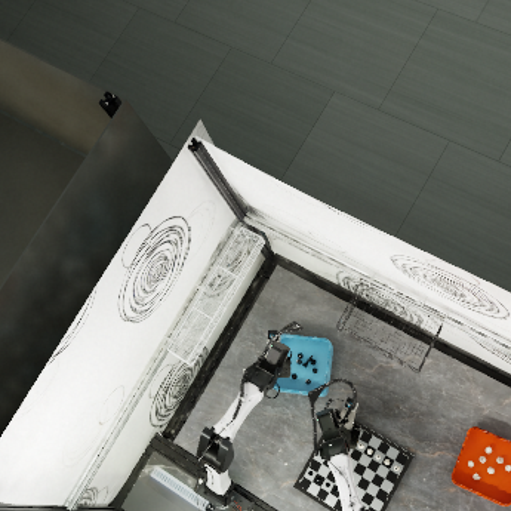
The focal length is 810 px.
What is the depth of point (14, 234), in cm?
316.6
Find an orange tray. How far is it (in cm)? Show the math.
Location: (499, 488)
Opposite edges: (478, 494), (502, 438)
Span in the image = √((502 - 478)² + (494 - 438)²) = 61 px
Physical span ≈ 18.6 cm
Distance = focal length × physical span / span in the image = 810 × 18.6 / 61 = 247.0 cm
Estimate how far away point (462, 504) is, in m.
2.48
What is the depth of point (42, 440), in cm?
207.9
